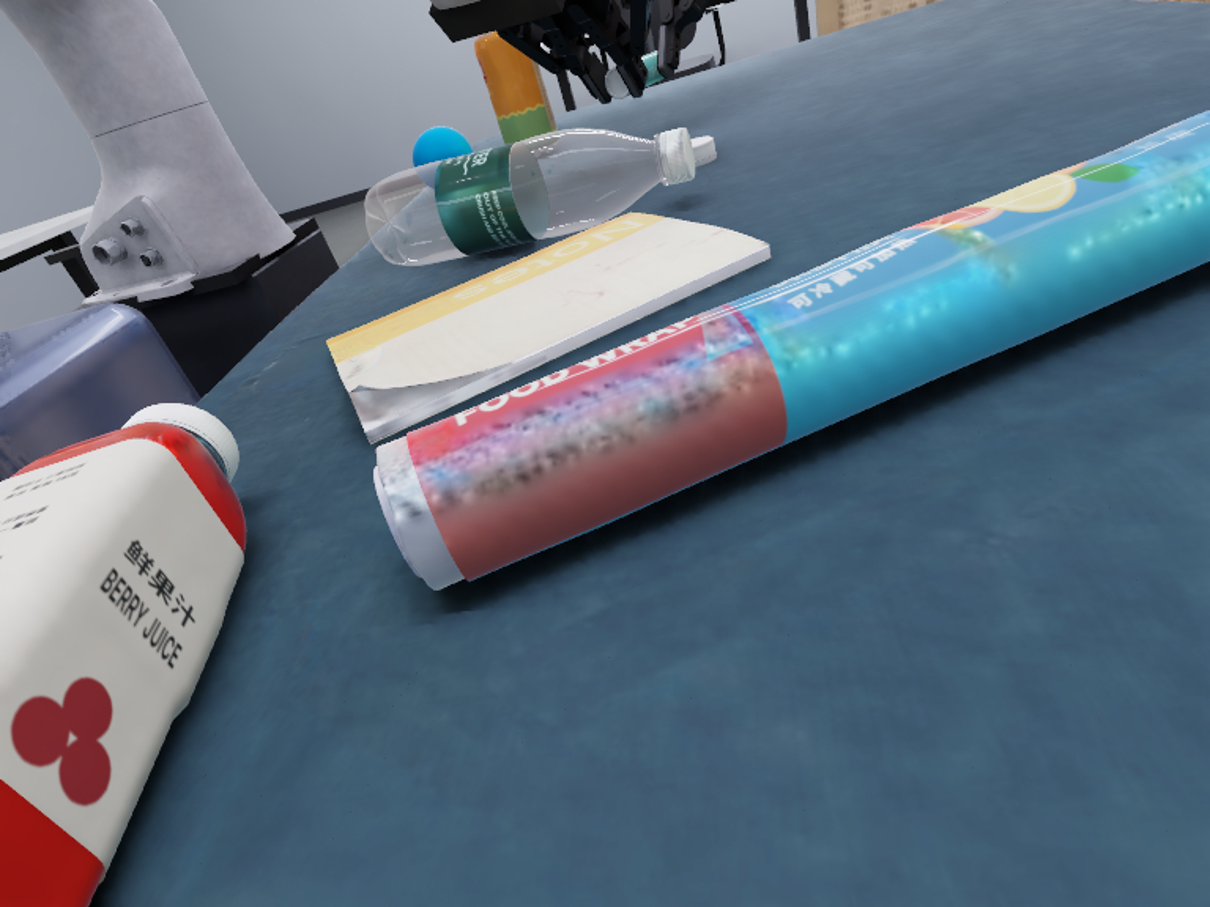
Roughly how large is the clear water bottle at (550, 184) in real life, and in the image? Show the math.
Real span ~ 20.9 cm
Edge pixels: (367, 231), (661, 157)
Apparent span = sqrt((661 - 367)**2 + (231 - 157)**2) = 303 px
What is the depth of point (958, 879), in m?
0.11
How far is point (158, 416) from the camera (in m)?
0.26
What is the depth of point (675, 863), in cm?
12.6
